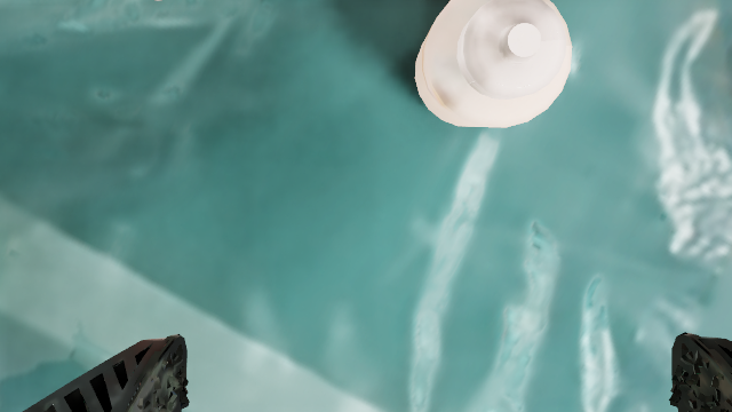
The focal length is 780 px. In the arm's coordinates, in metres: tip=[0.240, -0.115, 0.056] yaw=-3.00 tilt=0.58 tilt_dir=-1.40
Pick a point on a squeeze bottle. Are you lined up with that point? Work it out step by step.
Squeeze bottle: at (462, 68)
Where the gripper would land: (396, 199)
Gap right in the picture: about 0.013 m
Gap up in the picture: about 0.037 m
Picture right, in the arm's axes = (cos(yaw), sin(yaw)) = (cos(-3.00), sin(-3.00)) = (-0.990, -0.141)
Picture up, in the arm's axes = (-sin(yaw), cos(yaw)) = (0.141, -0.990)
Move = gap right * picture right + gap up * picture up = 0.013 * (-0.990, -0.141) + 0.037 * (0.141, -0.990) = (-0.008, -0.038) m
New position = tip + move = (0.240, -0.115) + (-0.008, -0.038) = (0.232, -0.153) m
Length of the move = sqrt((-0.008)^2 + (-0.038)^2) = 0.039 m
Lined up (within 0.02 m)? 0.039 >= 0.02, so no
